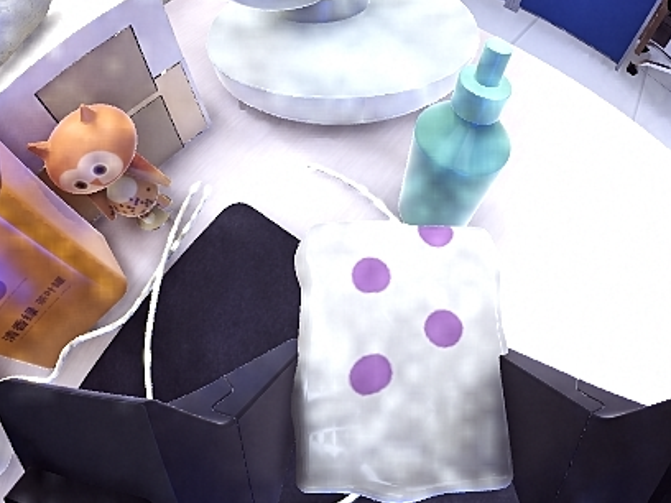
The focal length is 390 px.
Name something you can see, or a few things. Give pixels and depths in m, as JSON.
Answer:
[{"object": "yellow canister", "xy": [68, 270], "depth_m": 0.161}, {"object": "toy owl", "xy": [91, 156], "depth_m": 0.150}, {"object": "green bottle", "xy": [451, 193], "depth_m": 0.165}]

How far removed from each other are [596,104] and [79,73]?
1.200 ft

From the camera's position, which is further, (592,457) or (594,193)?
(594,193)

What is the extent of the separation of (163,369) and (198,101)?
16.6 cm

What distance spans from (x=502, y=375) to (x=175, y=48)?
0.225m

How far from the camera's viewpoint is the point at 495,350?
8.9cm

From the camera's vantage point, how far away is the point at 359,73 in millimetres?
224

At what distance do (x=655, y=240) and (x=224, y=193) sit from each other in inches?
11.61

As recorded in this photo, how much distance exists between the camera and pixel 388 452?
78 millimetres

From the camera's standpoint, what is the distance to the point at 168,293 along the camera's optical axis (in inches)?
8.06

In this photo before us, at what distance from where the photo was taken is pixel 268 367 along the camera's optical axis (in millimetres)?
80

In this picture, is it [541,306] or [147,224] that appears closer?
[541,306]

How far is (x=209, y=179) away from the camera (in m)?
0.239

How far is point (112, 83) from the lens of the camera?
17.6cm

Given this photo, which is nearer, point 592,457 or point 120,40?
point 592,457

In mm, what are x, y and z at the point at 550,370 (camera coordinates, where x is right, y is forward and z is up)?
(48, 75, -26)

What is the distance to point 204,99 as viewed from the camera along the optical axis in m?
0.272

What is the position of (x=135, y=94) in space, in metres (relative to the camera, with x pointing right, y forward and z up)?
(-0.115, 0.192, 0.093)
